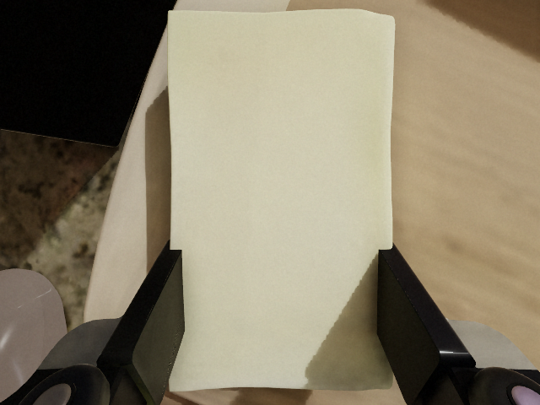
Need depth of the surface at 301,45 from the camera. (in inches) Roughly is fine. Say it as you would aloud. three inches
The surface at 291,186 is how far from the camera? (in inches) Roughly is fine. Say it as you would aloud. three inches
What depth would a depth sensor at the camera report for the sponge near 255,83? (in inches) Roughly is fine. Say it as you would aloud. three inches
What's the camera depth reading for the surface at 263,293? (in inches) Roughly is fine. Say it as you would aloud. three inches
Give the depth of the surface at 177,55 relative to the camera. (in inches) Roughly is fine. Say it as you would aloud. three inches
